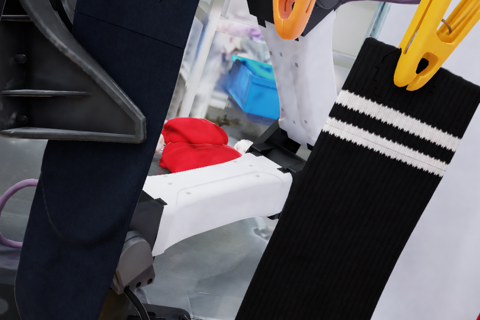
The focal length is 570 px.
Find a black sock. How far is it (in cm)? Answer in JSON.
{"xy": [395, 127], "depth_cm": 26.3}
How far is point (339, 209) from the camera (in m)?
0.276
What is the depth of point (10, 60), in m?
0.299
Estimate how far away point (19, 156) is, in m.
0.818
